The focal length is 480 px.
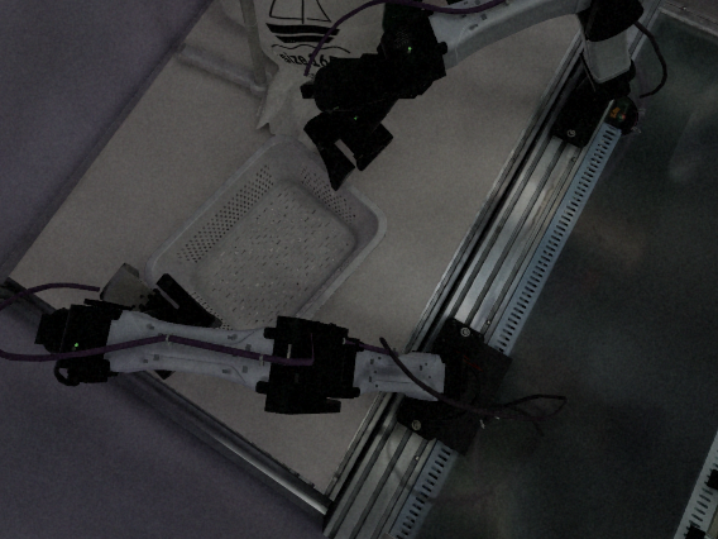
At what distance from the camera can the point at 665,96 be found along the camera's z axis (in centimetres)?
97.0

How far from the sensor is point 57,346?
55.0cm

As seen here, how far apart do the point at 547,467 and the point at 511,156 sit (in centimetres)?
55.6

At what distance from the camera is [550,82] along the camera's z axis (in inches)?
38.92

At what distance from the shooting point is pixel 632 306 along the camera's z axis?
0.90 m

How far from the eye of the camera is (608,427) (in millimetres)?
862

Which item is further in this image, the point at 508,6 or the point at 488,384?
the point at 488,384

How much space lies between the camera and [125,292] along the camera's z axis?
0.67m

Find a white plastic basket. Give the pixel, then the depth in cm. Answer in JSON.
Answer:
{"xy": [374, 228], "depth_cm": 81.3}

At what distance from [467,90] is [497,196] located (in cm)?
22.5

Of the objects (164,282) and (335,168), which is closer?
(164,282)

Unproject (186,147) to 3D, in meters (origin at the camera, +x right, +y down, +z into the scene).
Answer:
(-0.347, -0.245, 0.931)

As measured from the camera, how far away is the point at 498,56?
98.2 centimetres

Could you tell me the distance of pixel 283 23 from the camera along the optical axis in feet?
2.89

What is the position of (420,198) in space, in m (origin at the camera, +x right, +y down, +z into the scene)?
(0.114, -0.137, 0.924)

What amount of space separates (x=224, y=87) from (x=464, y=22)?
1.857 ft

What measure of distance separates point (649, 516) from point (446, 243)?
21.09 inches

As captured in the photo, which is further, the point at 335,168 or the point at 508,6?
the point at 335,168
